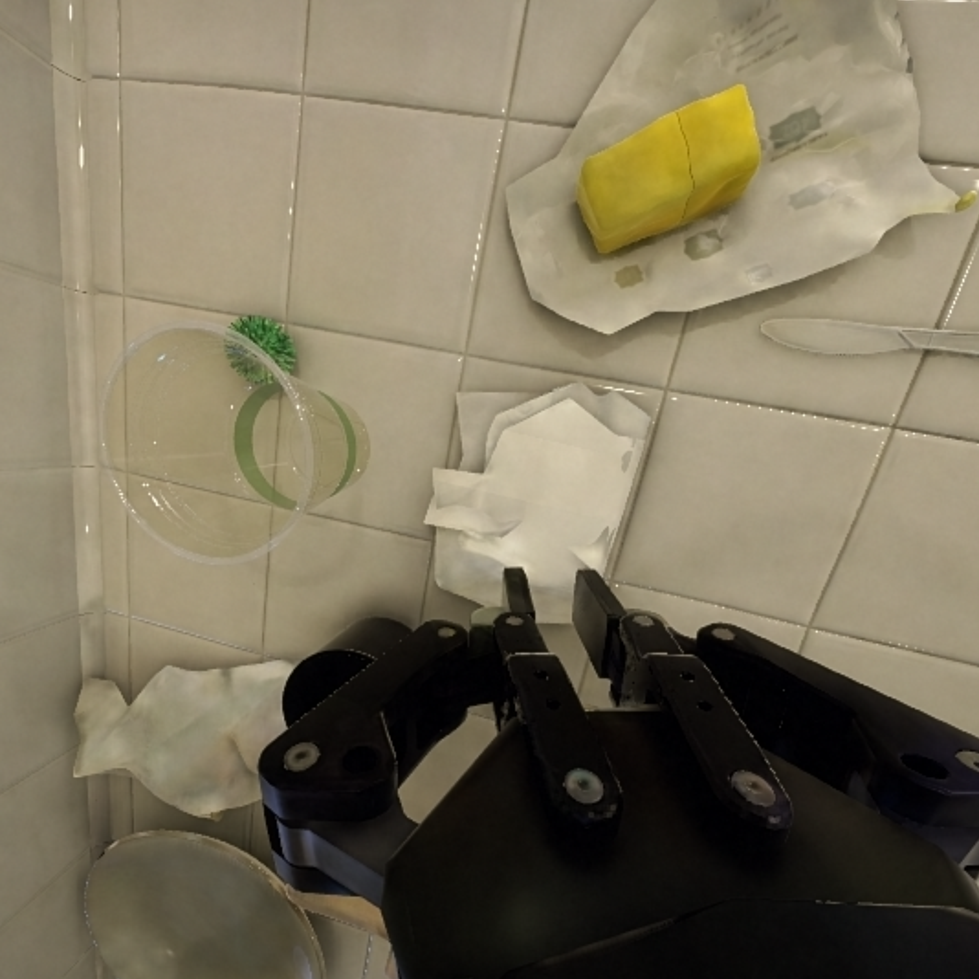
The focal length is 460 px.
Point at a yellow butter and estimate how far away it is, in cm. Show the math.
Pixel: (649, 160)
Edge pixels: (621, 143), (655, 234)
Size in pixels = sqrt((655 - 621)^2 + (234 - 143)^2) = 97 px
Physical size: about 4.2 cm
Depth = focal length * physical size / size in pixels = 460 * 4.2 / 97 = 19.9 cm
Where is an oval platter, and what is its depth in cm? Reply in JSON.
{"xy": [167, 890], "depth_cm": 39.9}
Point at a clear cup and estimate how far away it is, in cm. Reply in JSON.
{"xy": [233, 481], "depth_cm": 24.6}
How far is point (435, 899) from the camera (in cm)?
6.0
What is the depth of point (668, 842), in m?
0.068
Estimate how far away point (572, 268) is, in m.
0.235
